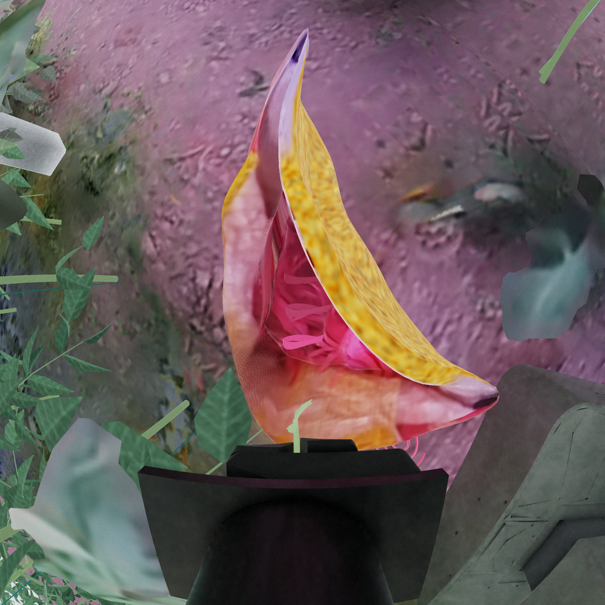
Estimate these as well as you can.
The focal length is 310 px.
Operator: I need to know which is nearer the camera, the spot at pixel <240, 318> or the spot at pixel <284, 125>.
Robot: The spot at pixel <284, 125>
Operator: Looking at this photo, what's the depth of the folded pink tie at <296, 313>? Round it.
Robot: Roughly 38 centimeters
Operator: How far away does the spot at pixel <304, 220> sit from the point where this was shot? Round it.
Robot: Roughly 18 centimeters
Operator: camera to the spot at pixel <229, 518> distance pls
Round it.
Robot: Roughly 8 centimeters
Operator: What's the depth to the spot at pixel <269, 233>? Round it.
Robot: Roughly 40 centimeters
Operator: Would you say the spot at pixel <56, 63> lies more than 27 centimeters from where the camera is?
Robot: Yes
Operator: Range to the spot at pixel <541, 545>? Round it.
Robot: Roughly 28 centimeters
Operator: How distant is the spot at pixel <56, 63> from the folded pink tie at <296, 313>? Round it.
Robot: Roughly 123 centimeters
